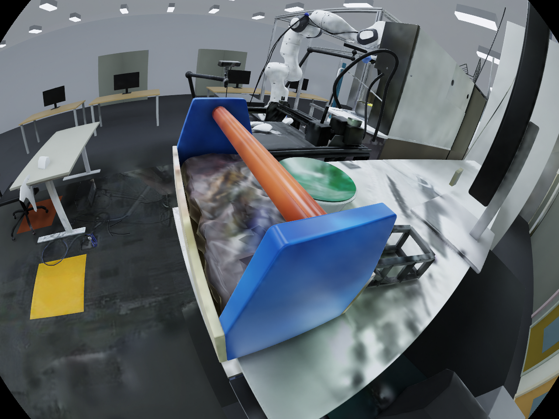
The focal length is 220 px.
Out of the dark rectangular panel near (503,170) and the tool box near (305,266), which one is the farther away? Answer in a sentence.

Between the dark rectangular panel near (503,170) and the tool box near (305,266), the more distant from the lens is the dark rectangular panel.

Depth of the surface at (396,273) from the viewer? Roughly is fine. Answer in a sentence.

The surface at (396,273) appears at a camera distance of 23 centimetres.

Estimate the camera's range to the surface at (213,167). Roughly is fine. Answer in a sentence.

Along the camera's viewing axis, the surface at (213,167) is 25 centimetres out.

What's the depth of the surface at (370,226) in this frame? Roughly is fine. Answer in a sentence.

The distance from the camera to the surface at (370,226) is 9 centimetres.

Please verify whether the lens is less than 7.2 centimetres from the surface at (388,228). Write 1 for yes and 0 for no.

0

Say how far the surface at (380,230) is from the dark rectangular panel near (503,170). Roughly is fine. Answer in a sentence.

Measured in 3D, the distance from the surface at (380,230) to the dark rectangular panel near (503,170) is 21 centimetres.

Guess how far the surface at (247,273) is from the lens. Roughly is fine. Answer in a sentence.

Relative to the camera, the surface at (247,273) sits at a depth of 9 centimetres.

